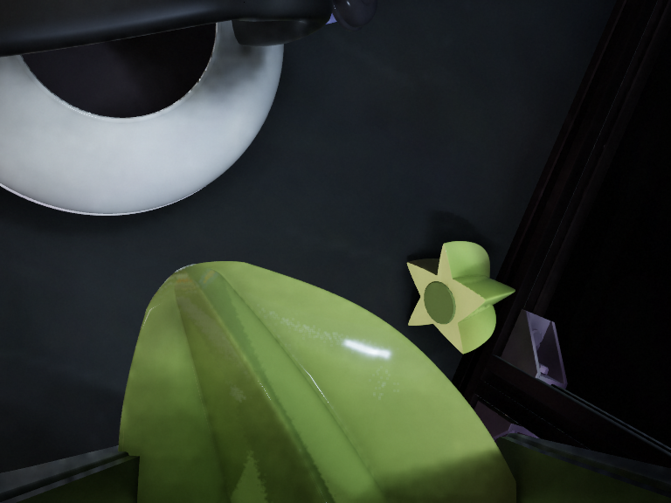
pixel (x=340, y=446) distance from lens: 0.071 m.
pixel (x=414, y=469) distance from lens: 0.077 m.
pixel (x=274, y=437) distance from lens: 0.064 m.
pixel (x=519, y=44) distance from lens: 0.310 m.
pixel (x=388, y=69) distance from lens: 0.289 m.
